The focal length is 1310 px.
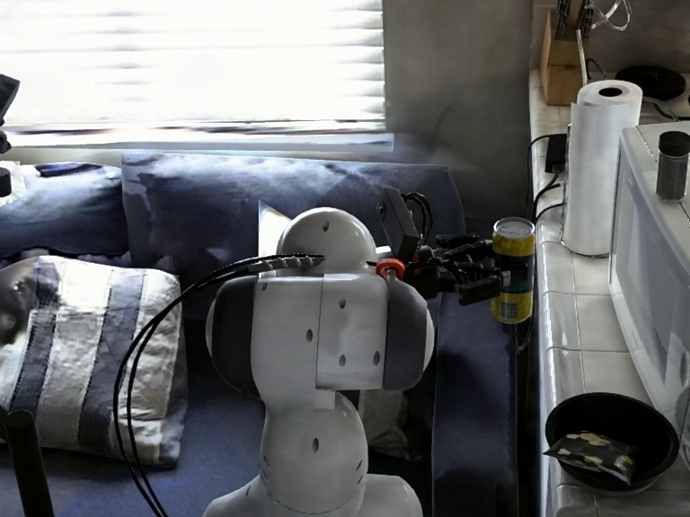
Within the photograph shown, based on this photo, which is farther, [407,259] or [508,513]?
[508,513]

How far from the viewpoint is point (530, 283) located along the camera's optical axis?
5.862ft

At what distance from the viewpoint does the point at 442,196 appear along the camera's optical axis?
9.102 ft

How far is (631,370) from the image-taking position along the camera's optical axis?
2.005 metres

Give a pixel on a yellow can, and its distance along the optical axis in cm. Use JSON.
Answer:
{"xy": [511, 250], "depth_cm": 174.4}

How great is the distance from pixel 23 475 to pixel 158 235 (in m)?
1.402

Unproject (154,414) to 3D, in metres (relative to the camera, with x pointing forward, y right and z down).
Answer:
(2.584, -0.375, 0.308)

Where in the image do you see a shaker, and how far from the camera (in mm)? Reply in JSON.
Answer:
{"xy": [668, 191], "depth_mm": 1814}

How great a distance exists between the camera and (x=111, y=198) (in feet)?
9.372

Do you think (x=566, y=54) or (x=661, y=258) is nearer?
(x=661, y=258)

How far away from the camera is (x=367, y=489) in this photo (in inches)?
57.97

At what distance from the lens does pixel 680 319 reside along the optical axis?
1748mm

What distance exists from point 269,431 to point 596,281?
42.44 inches

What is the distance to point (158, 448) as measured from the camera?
255.9 centimetres

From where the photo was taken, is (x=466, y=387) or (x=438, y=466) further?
(x=466, y=387)

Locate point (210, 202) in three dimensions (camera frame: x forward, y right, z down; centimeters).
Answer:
(276.0, -28.3, -11.8)

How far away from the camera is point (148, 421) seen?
2574 millimetres

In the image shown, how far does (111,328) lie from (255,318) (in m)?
1.468

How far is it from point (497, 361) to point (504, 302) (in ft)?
2.534
